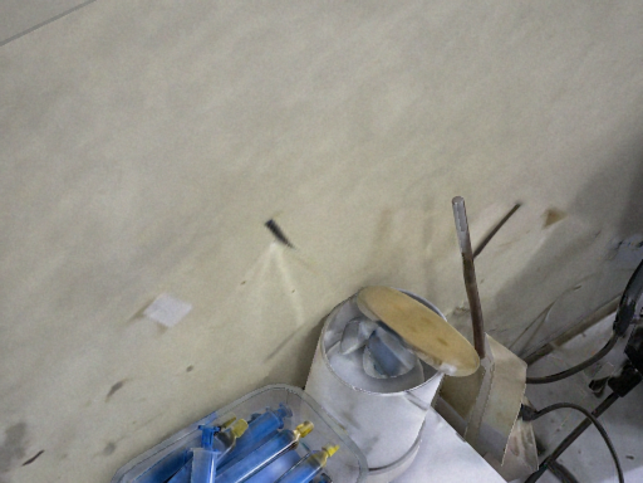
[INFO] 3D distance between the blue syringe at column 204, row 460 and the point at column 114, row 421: 69 mm.
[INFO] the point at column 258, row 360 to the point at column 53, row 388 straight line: 187 mm.
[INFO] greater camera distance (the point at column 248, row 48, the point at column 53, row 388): The point at column 53, row 388.
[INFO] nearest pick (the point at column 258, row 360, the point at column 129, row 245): The point at column 129, row 245.
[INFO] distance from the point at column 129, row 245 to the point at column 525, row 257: 466 mm.
